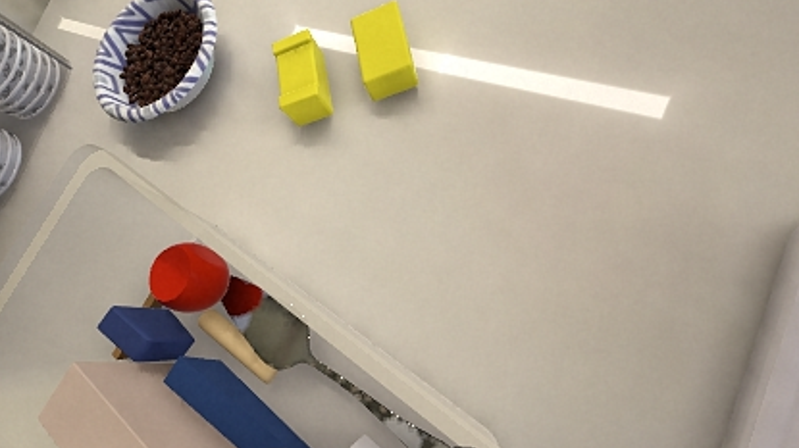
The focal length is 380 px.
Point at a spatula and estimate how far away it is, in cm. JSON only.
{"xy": [270, 335], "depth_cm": 28.7}
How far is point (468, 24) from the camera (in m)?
0.30
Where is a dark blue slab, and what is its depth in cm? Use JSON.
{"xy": [210, 379], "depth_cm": 27.7}
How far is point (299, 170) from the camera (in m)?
0.33
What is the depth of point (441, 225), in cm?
27.8
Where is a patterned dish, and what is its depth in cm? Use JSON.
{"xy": [156, 4], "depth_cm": 39.5}
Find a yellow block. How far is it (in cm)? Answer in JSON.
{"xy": [382, 77], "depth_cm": 29.2}
